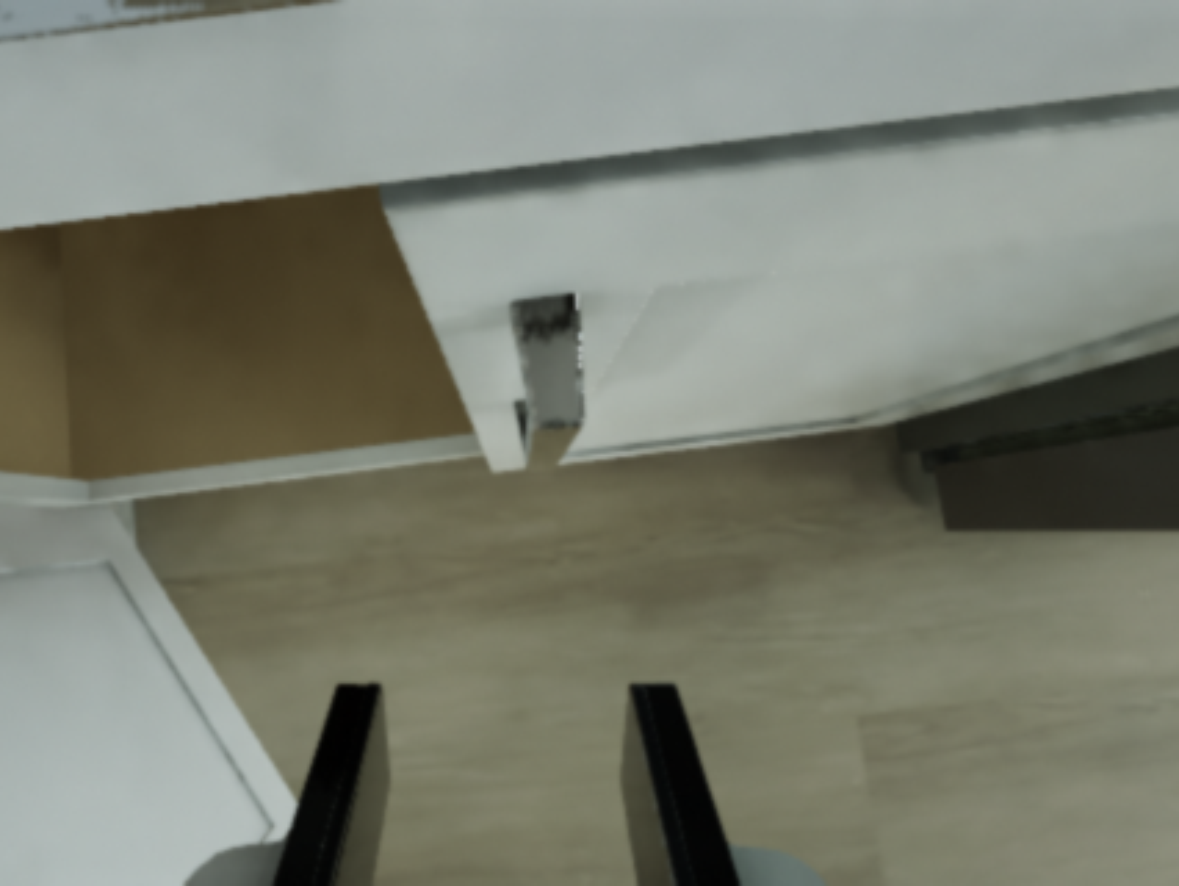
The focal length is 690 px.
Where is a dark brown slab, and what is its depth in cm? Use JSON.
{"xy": [1119, 472], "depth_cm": 48.4}
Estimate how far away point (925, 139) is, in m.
0.111
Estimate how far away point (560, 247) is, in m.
0.135
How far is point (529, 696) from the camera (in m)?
0.756
